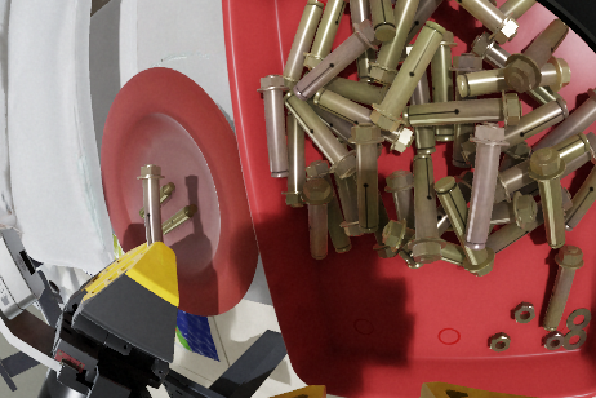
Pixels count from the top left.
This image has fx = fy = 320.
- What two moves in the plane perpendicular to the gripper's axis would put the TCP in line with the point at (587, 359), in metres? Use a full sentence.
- Aligning the claw with the point at (587, 359) in the tool frame takes 0.161 m to the right and 0.072 m down.
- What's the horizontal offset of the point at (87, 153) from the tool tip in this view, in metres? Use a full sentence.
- Relative to the jaws, the side-to-side position of the point at (87, 153) is 0.266 m to the left.
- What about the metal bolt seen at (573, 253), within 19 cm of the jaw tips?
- yes
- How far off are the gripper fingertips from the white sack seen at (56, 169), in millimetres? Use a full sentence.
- From the end effector fingertips to the white sack seen at (56, 169) it is 329 mm.
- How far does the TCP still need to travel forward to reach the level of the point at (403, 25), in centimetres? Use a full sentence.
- To be level with the point at (403, 25), the gripper must still advance 8.7 cm.
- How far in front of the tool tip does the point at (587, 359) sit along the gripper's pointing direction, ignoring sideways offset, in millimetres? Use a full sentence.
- The approach depth from the fingertips to the point at (587, 359) is about 62 mm.
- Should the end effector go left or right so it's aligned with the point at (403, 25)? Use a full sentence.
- From the hand's current position, the point at (403, 25) is to the right.
